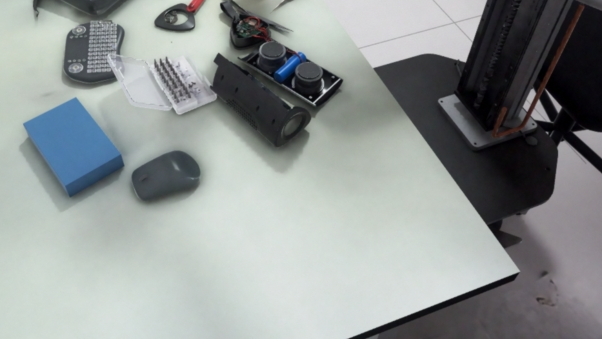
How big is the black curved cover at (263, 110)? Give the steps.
Physical size ~ 15.7 cm
Opposite edges: (214, 78), (299, 133)
Apparent size = sqrt((299 - 214)**2 + (133 - 78)**2) = 101 px
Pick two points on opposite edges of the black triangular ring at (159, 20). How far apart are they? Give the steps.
Physical size ~ 6.7 cm
Opposite edges: (157, 17), (194, 17)
Apparent size = 194 - 157 = 37 px
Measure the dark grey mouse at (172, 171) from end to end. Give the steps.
Physical size ~ 9.4 cm
Opposite edges: (132, 183), (197, 164)
Apparent size = sqrt((197 - 132)**2 + (183 - 164)**2) = 68 px
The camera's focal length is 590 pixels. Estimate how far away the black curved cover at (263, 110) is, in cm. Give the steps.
Distance = focal length * physical size / apparent size = 590 * 15.7 / 101 = 91.7 cm
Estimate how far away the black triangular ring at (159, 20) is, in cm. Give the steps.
Distance = focal length * physical size / apparent size = 590 * 6.7 / 37 = 106.8 cm
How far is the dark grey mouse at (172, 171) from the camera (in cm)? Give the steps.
Distance = focal length * physical size / apparent size = 590 * 9.4 / 68 = 81.6 cm
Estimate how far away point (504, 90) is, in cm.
131.3
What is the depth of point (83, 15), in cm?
107.5
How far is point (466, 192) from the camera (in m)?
1.34
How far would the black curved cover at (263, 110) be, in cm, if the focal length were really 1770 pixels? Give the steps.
Distance = focal length * physical size / apparent size = 1770 * 15.7 / 101 = 275.1 cm
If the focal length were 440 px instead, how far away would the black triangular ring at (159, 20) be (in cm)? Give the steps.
Distance = focal length * physical size / apparent size = 440 * 6.7 / 37 = 79.7 cm
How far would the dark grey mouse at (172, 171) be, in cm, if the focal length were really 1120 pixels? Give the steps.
Distance = focal length * physical size / apparent size = 1120 * 9.4 / 68 = 154.8 cm
